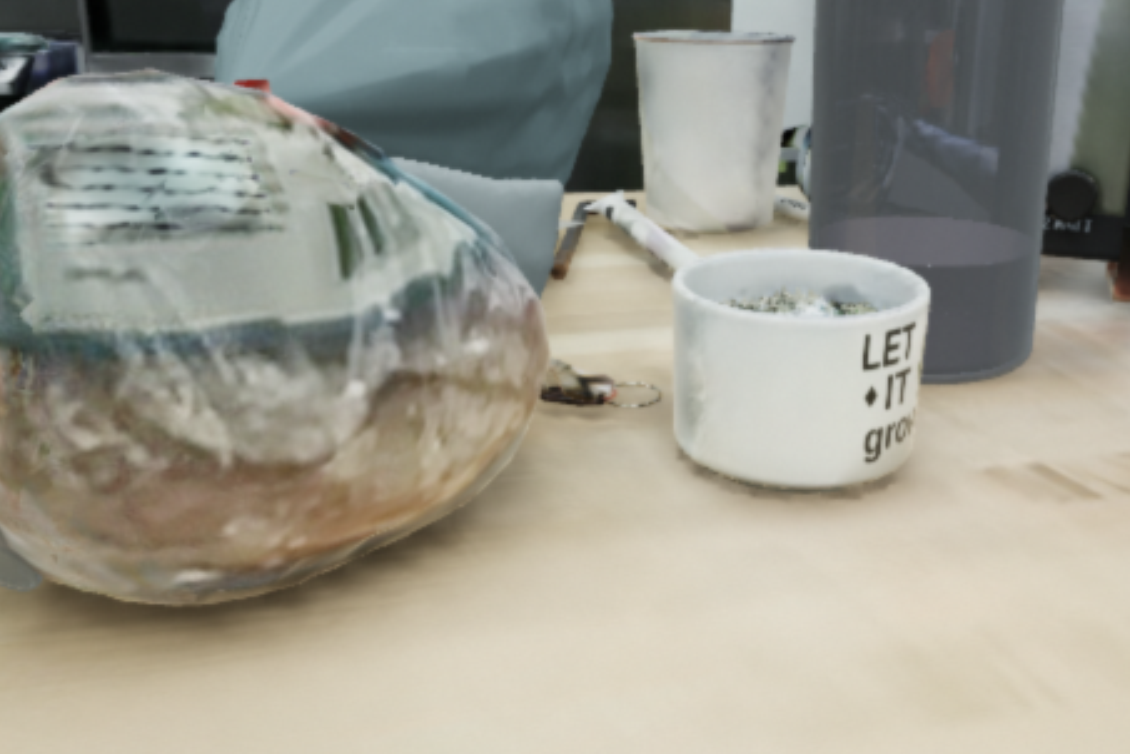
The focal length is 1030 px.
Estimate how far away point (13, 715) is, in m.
0.212
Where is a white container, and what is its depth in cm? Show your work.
Pixel: (789, 328)
Edges: (673, 364), (920, 378)
Size in pixels = √((920 − 673)² + (378 − 364)²) = 247 px
Actual size ≈ 7.4 cm
Depth = focal length × actual size / size in pixels = 1030 × 7.4 / 247 = 30.9 cm
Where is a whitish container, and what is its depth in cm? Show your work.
Pixel: (694, 156)
Edges: (641, 130), (780, 135)
Size in pixels = √((780 − 641)² + (135 − 130)²) = 139 px
Actual size ≈ 8.4 cm
Depth = focal length × actual size / size in pixels = 1030 × 8.4 / 139 = 62.2 cm
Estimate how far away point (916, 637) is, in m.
0.242
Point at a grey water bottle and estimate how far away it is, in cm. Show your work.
Pixel: (956, 58)
Edges: (813, 108), (1052, 116)
Size in pixels = √((1052 − 813)² + (116 − 108)²) = 239 px
Actual size ≈ 8.7 cm
Depth = focal length × actual size / size in pixels = 1030 × 8.7 / 239 = 37.5 cm
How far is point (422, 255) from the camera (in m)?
0.241
